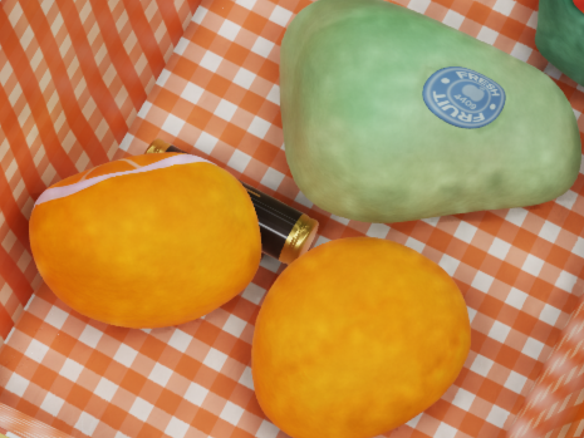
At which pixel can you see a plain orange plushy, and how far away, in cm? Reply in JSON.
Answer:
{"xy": [324, 364], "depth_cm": 70.9}

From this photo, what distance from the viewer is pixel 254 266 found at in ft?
2.385

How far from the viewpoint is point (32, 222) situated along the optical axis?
71.9 centimetres

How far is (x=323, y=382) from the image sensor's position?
2.330 ft

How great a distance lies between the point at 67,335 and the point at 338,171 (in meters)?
0.089

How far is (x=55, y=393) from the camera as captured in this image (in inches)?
29.23

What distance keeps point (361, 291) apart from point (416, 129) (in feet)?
0.141

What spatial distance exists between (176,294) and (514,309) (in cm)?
9.6

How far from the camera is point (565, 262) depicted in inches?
29.89

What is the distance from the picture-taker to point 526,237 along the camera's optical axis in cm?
76.1

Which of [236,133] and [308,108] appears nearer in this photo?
[308,108]

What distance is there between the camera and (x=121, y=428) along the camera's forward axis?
739 mm

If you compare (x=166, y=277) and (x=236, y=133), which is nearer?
(x=166, y=277)

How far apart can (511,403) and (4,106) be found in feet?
0.514

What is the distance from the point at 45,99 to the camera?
0.721 meters

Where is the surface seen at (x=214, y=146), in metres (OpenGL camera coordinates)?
(-0.021, 0.020, -0.768)

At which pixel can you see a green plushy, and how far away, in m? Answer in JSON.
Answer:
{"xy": [397, 107], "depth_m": 0.710}

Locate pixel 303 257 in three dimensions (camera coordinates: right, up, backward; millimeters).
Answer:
(3, -10, -726)
